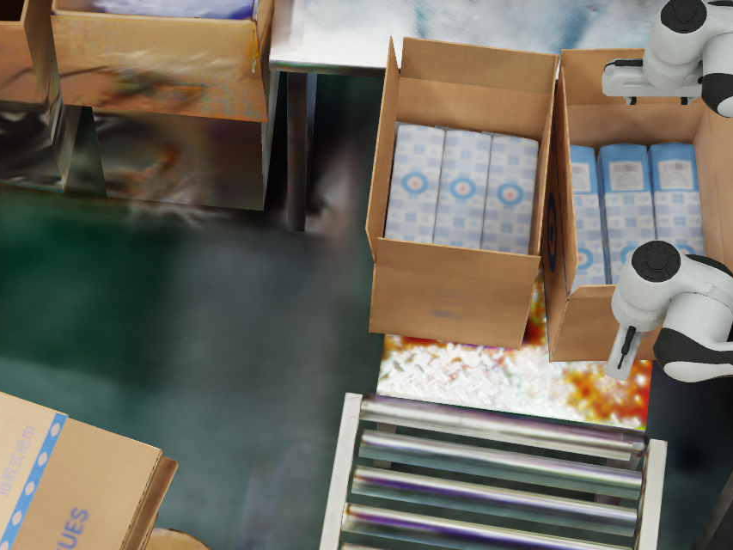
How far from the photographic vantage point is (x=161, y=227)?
4859 mm

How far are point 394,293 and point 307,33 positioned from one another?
505 millimetres

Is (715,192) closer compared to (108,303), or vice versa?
(715,192)

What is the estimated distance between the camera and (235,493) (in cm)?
462.6

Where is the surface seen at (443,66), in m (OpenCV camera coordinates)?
(0.138, -0.371, 4.072)

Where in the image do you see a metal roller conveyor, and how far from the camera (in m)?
(582, 440), 4.220 m

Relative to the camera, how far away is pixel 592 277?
13.570ft

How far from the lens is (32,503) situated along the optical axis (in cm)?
319.5

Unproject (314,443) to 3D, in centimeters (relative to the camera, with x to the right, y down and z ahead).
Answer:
(-10.7, 34.4, 467.4)

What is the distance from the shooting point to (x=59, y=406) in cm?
469.1

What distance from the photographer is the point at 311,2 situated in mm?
4181

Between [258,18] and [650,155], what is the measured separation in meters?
0.777

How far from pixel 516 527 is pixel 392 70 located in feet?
3.555

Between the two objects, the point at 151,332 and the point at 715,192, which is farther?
the point at 151,332

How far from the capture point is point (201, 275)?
189.64 inches

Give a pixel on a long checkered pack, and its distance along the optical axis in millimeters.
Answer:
[507,201], 4191 millimeters

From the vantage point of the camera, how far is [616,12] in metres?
4.191

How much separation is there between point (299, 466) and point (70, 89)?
91.6 cm

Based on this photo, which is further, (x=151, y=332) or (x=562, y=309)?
(x=151, y=332)
